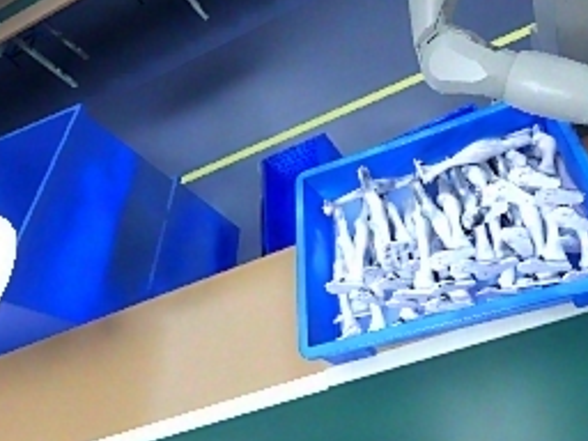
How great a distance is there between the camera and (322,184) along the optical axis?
47.39 inches

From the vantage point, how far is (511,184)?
0.81 meters

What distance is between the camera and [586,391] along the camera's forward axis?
759 millimetres

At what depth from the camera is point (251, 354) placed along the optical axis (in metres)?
1.20

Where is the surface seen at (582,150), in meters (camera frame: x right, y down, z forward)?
(0.601, -0.145, 0.798)

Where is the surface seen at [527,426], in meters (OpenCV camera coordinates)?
(0.447, 0.375, 0.794)

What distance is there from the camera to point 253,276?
131.5cm

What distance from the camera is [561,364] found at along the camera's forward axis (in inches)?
31.46

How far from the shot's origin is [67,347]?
62.65 inches

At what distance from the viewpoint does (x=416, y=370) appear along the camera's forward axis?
952 mm

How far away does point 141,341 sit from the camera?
143.3 centimetres
